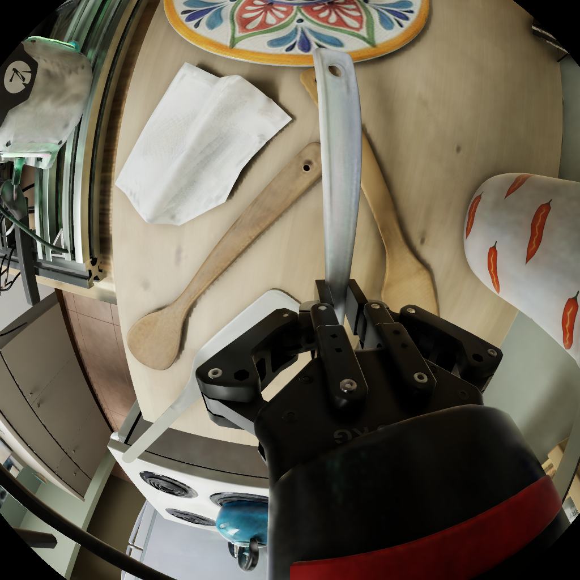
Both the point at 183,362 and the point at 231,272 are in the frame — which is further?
the point at 183,362

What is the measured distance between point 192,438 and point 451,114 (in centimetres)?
78.7

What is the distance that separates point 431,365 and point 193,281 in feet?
0.70

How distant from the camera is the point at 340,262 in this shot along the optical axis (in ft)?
0.49

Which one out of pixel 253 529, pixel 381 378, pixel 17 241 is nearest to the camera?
pixel 381 378

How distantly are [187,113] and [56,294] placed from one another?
5.924ft

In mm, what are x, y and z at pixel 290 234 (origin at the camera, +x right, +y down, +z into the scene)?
(0, -50, 226)

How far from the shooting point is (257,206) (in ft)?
0.67

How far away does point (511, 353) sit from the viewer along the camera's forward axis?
263 millimetres

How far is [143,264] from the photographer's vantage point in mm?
238

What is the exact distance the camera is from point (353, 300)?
0.468 feet

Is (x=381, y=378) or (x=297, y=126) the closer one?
(x=381, y=378)

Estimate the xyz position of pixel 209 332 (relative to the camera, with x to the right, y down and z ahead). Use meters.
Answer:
(-0.091, 0.048, 0.271)

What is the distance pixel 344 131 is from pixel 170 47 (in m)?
0.21

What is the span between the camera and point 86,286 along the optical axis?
263mm

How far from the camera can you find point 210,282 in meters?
0.23

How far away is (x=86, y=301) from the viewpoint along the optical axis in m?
1.29
